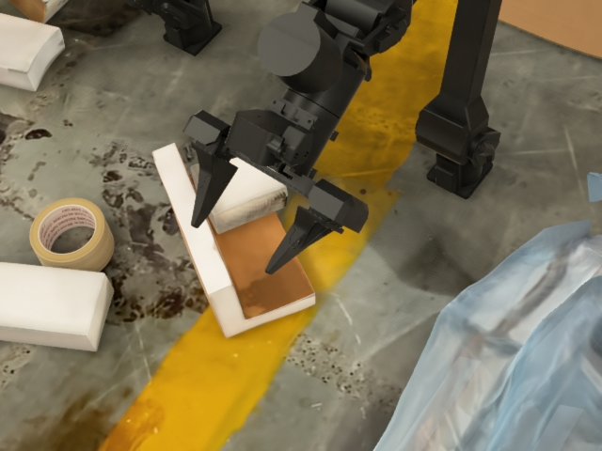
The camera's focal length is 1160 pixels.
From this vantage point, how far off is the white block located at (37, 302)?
1.42m
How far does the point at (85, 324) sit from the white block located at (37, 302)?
0.07m
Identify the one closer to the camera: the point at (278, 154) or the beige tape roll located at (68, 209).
The point at (278, 154)
